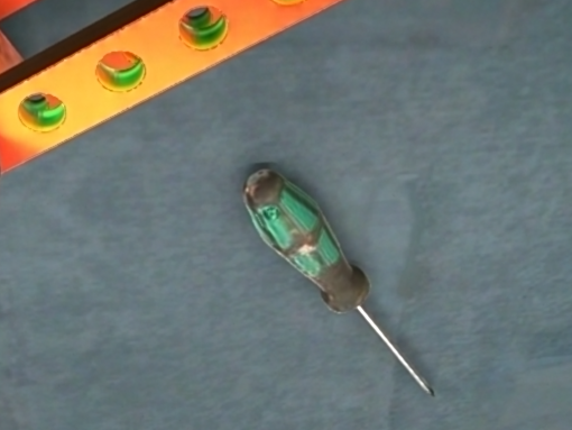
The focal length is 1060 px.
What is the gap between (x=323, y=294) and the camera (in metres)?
0.48

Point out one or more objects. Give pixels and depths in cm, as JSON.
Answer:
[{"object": "orange rack", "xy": [95, 79], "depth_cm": 28.1}, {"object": "green handled screwdriver", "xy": [292, 238], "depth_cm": 44.1}]

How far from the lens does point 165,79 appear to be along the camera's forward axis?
0.28 m

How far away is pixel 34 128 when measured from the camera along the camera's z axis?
28.9 centimetres

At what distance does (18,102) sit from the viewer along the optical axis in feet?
0.92

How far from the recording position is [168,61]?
0.920 feet
